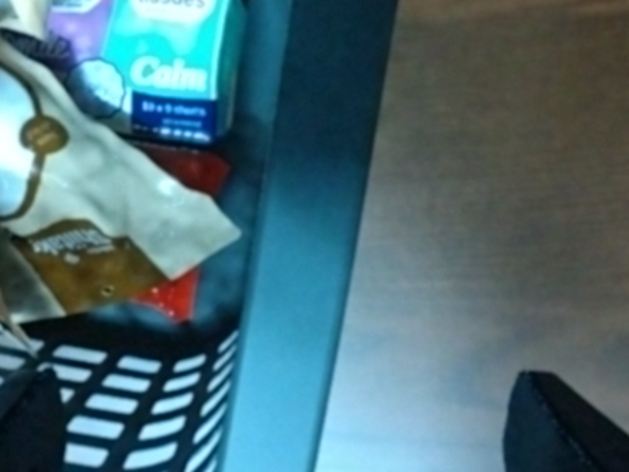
**Which would the camera see as farther away: the surface at column 323, row 337 or the surface at column 539, row 138?**
the surface at column 539, row 138

**Camera distance of the surface at column 602, row 385?**
approx. 0.422 m

**Quick one: the surface at column 83, row 261 or the surface at column 628, row 304, which is farther out from the camera?**
the surface at column 628, row 304

**What is the depth value of the surface at column 586, row 122?**
approx. 0.402 m

**Tell me the distance from the camera to the surface at column 172, row 201.**
approx. 0.322 m

**how far the surface at column 323, row 337 from the surface at column 83, row 261**
approx. 0.239 m

